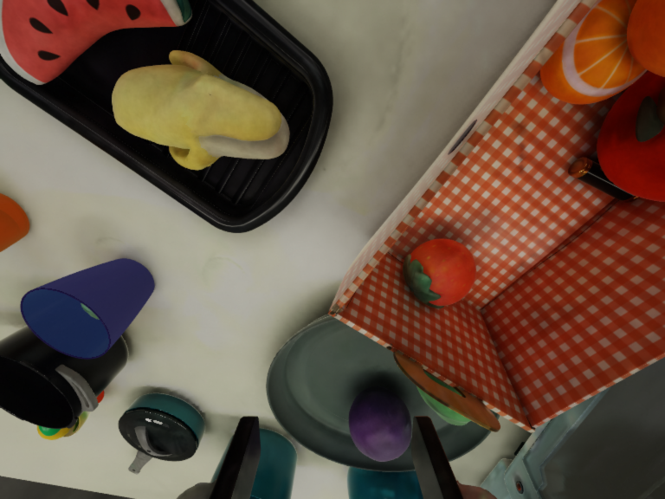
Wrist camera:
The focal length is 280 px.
Prompt: Could you check if the red fruit at (455,267) is closer to the camera than 0.4 meters?
Response: yes

Prompt: Along the optical axis, what's the offset from the banana toy at (232,110) to the blue cup at (112,284)?
Response: 0.093 meters

Prompt: In terms of depth, which comes first from the camera: pixel (265,118) or pixel (359,337)?
Response: pixel (265,118)

